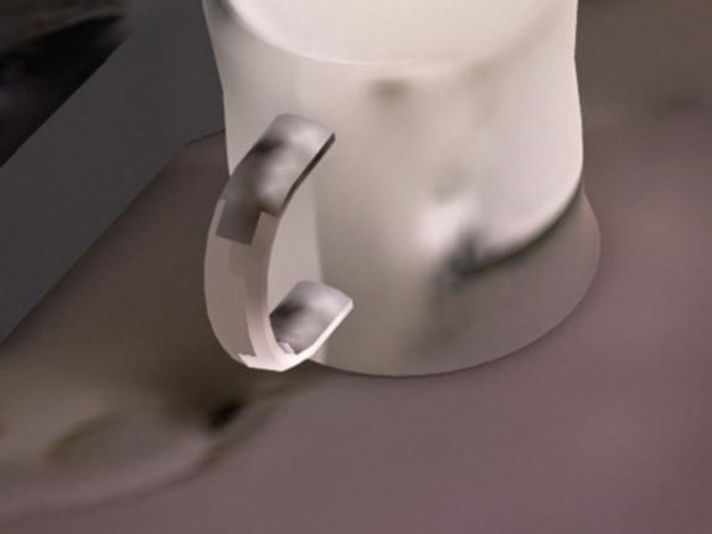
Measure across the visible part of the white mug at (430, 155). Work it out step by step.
Physical size ~ 7.0 cm
Edges: (228, 158), (582, 153)
Apparent size = sqrt((582 - 228)**2 + (158 - 153)**2) = 354 px
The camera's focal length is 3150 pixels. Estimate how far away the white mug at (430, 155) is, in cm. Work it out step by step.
Depth = focal length * physical size / apparent size = 3150 * 7.0 / 354 = 62.3 cm
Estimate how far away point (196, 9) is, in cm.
66.6
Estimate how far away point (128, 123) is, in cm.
66.1
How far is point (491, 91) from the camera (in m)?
0.589
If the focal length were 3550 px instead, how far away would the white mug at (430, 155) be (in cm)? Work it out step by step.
Depth = focal length * physical size / apparent size = 3550 * 7.0 / 354 = 70.2 cm
